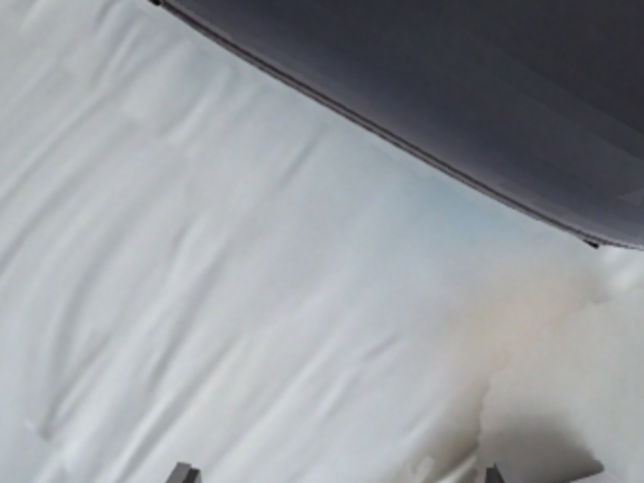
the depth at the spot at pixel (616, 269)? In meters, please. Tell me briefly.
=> Its depth is about 0.220 m.
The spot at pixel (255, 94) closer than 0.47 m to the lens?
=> Yep.
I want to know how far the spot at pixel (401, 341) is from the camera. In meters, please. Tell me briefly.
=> 0.220 m, roughly.
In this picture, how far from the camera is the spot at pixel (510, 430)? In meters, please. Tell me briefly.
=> It's roughly 0.225 m from the lens.
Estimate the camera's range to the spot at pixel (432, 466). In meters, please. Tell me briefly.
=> It's roughly 0.223 m from the lens.
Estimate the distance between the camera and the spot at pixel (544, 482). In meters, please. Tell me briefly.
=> The spot at pixel (544, 482) sits about 0.228 m away.
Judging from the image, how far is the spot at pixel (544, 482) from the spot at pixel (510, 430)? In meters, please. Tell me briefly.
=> Approximately 0.039 m.
